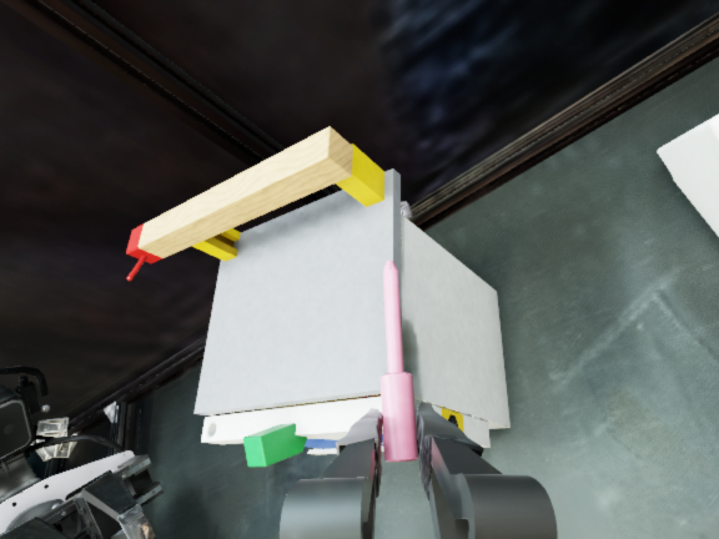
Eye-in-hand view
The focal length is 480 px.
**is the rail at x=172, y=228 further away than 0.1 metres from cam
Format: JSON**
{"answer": true}

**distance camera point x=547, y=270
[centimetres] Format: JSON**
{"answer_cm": 35.8}

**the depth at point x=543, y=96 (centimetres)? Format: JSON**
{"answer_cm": 37.2}

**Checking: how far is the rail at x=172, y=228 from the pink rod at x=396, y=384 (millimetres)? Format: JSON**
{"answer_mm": 194}

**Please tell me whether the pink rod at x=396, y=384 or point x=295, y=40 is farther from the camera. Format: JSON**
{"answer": "point x=295, y=40"}

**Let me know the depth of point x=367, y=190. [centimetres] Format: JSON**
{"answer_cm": 26.1}

